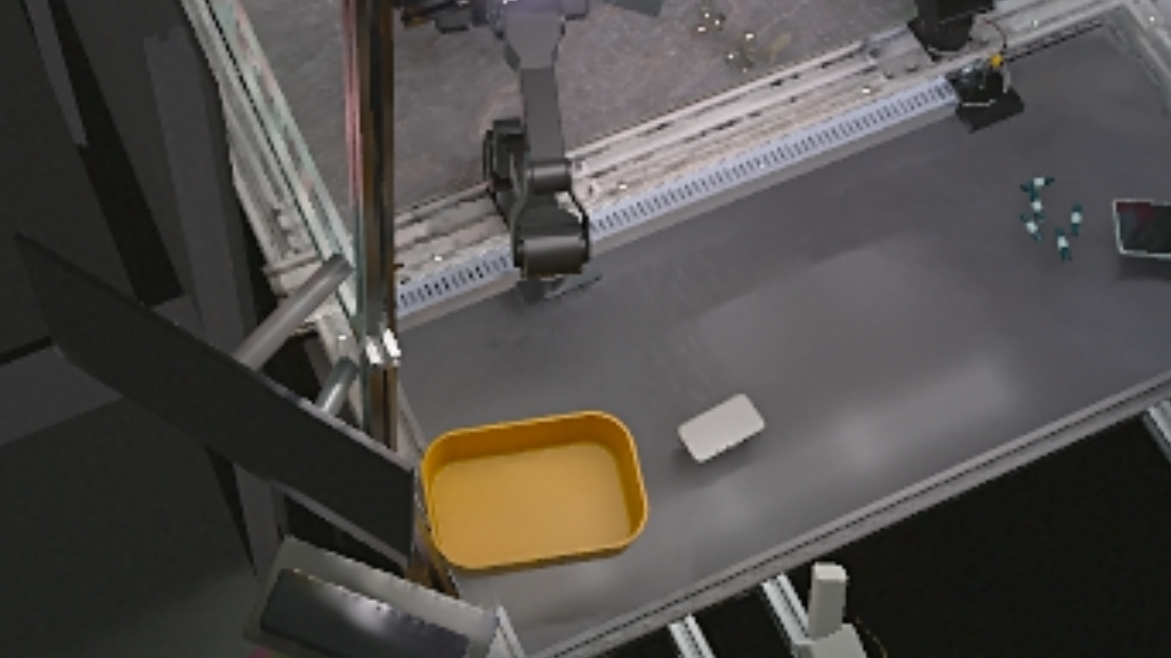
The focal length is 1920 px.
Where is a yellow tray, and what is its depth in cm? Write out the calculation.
Pixel: (491, 484)
Endpoints: (428, 509), (643, 479)
Size in pixels = sqrt((643 - 428)^2 + (509 - 479)^2) = 217 px
Real size: about 24.4 cm
Distance from the camera = focal length * real size / size in pixels = 1920 * 24.4 / 217 = 215.9 cm
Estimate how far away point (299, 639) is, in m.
1.70
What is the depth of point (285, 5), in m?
2.54
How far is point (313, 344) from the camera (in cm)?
232.9
